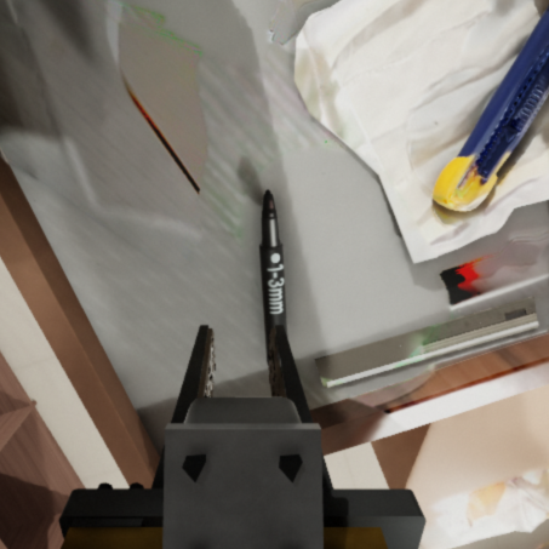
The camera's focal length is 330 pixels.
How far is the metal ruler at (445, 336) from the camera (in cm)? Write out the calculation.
Real span: about 16.3 cm
Opposite edges: (318, 373), (535, 311)
Span in pixels = sqrt((535 - 318)^2 + (373 - 311)^2) = 226 px
Depth = focal length * real span / span in pixels = 330 * 16.3 / 226 = 23.8 cm
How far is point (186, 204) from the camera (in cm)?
21.4
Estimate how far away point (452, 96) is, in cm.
19.9
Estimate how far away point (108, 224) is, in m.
0.215
